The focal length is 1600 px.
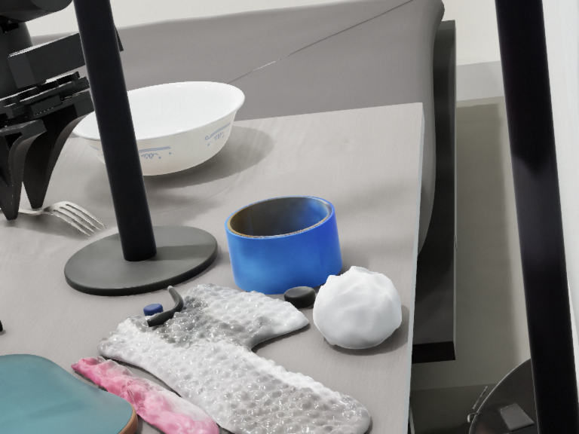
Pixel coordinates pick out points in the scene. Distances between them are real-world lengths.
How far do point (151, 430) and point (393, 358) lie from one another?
6.29 inches

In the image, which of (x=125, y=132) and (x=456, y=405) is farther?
(x=456, y=405)

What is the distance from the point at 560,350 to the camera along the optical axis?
56.06 inches

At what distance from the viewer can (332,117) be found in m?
1.484

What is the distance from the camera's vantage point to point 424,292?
229.1 cm

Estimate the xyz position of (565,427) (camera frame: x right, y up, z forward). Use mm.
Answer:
(249, -191, 1452)

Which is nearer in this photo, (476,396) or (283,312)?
(283,312)

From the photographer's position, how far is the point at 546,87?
1.340 metres

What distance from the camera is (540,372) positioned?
1437mm

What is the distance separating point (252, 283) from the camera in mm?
1135

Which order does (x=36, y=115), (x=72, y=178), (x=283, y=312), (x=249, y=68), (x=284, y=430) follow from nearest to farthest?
1. (x=284, y=430)
2. (x=283, y=312)
3. (x=36, y=115)
4. (x=72, y=178)
5. (x=249, y=68)

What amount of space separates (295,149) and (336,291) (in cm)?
38.8

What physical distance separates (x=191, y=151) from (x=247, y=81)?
1658 millimetres

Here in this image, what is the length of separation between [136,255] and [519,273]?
1759 mm

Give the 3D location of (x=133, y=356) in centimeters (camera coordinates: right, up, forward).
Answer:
(-10.2, -9.1, 105.4)

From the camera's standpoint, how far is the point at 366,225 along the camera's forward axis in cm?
122.5

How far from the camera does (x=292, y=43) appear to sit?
323.4 cm
